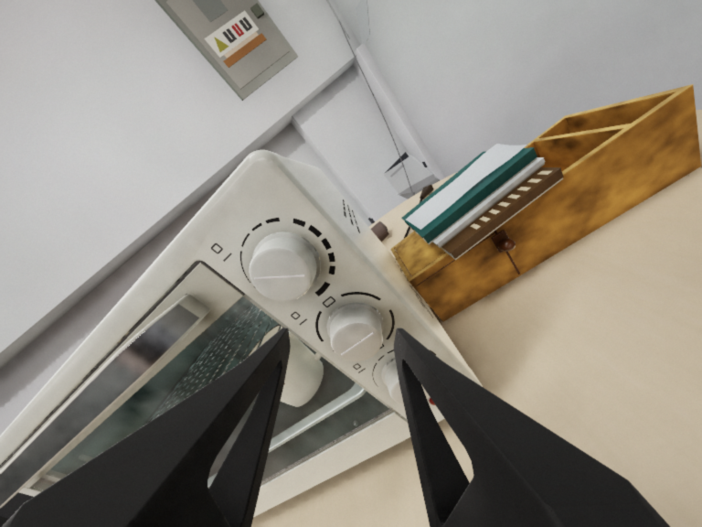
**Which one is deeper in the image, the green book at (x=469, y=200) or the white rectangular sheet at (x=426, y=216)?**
That would be the white rectangular sheet.

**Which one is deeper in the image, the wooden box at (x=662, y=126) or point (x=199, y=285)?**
That would be the wooden box at (x=662, y=126).

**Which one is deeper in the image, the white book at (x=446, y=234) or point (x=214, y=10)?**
That would be point (x=214, y=10).

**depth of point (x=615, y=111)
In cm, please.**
23.8 cm.

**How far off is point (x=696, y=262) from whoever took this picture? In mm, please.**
Somewhere near 169 mm.

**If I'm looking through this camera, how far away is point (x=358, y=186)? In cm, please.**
It's 160.5 cm away.

